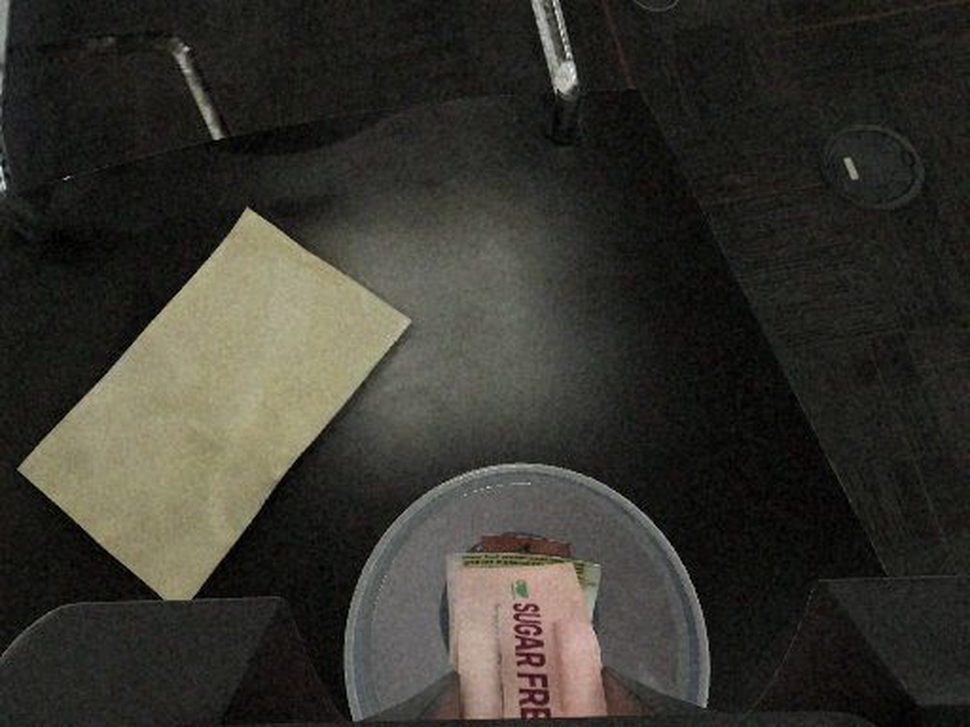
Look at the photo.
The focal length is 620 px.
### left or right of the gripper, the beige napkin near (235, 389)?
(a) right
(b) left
(b)

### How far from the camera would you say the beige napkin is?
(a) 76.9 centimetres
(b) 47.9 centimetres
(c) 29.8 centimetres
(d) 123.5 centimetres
(c)

